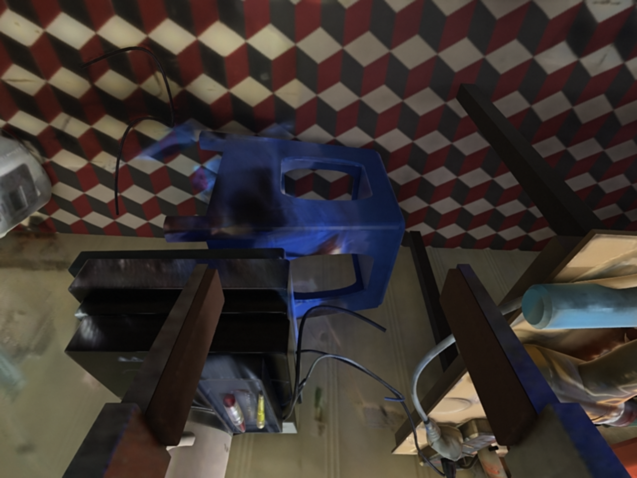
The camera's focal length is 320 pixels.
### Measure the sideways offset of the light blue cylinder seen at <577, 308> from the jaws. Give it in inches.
7.5 inches right

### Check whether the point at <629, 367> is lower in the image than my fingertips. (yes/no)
yes

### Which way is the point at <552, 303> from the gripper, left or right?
right

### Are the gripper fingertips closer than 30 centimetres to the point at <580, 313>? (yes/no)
yes

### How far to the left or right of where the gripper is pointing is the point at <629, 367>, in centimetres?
26.1 centimetres right

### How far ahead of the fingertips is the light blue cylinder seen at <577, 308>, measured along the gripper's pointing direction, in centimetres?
8.6 centimetres

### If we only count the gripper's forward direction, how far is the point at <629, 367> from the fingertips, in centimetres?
8.0 centimetres

